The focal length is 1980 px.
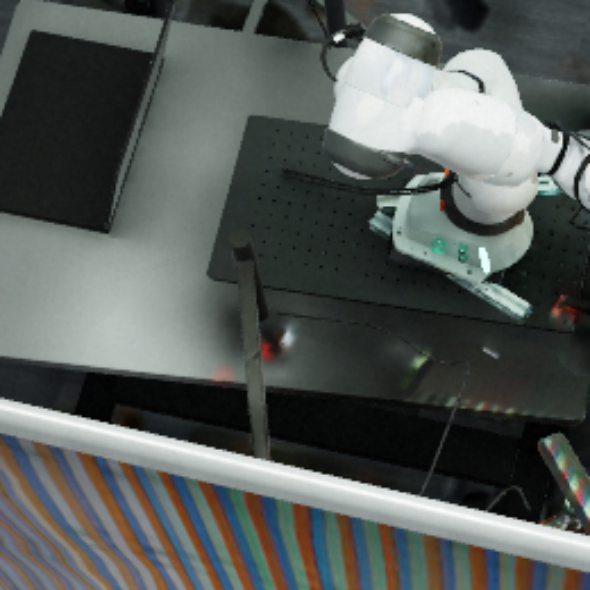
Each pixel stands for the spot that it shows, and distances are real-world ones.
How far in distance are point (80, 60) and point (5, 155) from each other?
21.4cm

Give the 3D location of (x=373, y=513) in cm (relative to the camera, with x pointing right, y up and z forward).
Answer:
(6.0, -16.9, 152.0)

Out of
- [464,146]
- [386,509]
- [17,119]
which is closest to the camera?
[386,509]

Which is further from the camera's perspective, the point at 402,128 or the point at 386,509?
the point at 402,128

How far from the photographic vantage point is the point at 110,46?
3418 mm

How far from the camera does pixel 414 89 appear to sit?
255.9 cm

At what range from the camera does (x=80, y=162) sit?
333.3cm

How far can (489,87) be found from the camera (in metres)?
2.831

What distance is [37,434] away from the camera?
1572 millimetres

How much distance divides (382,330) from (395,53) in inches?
24.07

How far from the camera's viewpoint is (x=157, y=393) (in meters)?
3.848

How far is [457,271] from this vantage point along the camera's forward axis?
3.153m

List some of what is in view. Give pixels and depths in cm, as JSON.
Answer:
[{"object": "laptop", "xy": [57, 98], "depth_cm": 338.6}]

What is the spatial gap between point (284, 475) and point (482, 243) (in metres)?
1.591

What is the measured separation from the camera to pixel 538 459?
12.341 feet

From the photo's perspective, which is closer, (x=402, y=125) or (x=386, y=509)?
(x=386, y=509)

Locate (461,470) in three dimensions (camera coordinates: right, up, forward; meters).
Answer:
(0.316, -0.333, 3.729)

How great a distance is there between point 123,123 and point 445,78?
0.782 meters
